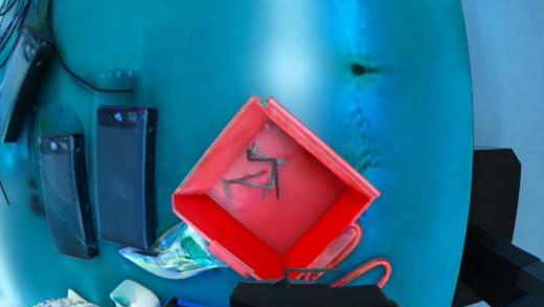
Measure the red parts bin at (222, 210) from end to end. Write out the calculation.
Real span ≈ 13.8 cm
Edges: (209, 146), (336, 255)
Span in pixels = √((336 − 209)² + (255 − 146)²) = 167 px
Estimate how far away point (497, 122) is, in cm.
100.6
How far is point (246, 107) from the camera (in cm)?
22.4
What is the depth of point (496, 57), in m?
1.00
